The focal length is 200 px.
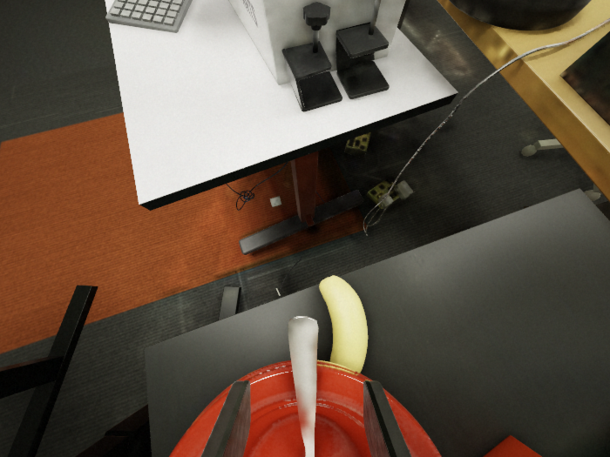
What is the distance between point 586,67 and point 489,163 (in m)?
1.135

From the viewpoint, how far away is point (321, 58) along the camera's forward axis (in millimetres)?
353

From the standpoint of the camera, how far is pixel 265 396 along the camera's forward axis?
0.117m

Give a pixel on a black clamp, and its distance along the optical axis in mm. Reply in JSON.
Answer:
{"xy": [355, 45], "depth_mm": 348}

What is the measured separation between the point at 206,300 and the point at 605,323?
1.035 metres

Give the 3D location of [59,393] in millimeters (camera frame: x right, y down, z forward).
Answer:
(-958, 654, 783)

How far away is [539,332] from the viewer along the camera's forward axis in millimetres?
175

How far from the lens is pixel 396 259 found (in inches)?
7.95

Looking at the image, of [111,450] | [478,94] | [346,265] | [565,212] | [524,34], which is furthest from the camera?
[478,94]

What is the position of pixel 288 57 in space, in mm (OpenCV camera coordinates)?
(-25, -299, 353)

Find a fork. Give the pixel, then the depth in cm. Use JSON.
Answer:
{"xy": [300, 340], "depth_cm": 10.6}

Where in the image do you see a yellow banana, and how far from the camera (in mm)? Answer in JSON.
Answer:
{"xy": [337, 293], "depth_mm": 167}

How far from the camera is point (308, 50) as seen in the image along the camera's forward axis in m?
0.361

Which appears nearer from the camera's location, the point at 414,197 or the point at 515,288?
the point at 515,288

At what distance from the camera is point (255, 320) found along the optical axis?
187 millimetres

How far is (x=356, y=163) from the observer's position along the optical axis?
1111 mm

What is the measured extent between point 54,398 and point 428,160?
1.997m

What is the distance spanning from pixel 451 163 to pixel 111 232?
1.845 meters

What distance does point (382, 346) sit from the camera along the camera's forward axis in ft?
0.576

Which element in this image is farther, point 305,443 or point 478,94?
point 478,94
